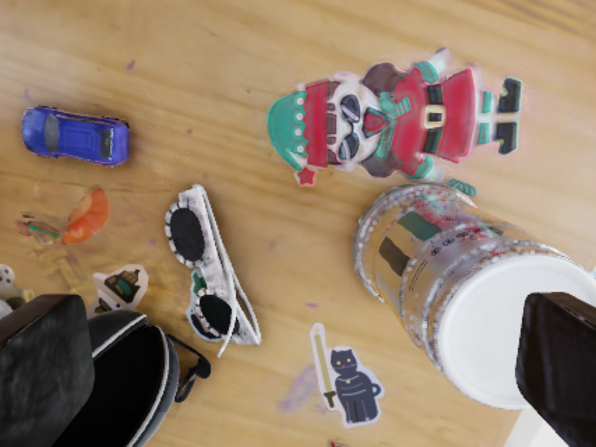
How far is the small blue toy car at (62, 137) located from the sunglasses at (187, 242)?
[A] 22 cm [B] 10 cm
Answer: B
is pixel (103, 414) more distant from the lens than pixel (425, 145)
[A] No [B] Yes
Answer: B
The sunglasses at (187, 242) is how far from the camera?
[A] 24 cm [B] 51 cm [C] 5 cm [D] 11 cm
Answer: A
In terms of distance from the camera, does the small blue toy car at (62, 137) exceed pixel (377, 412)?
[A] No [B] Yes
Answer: A
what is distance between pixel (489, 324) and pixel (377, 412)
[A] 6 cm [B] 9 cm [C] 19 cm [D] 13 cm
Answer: C
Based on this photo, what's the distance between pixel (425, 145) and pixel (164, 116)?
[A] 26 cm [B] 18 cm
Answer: B
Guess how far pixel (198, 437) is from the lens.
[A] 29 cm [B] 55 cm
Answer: A
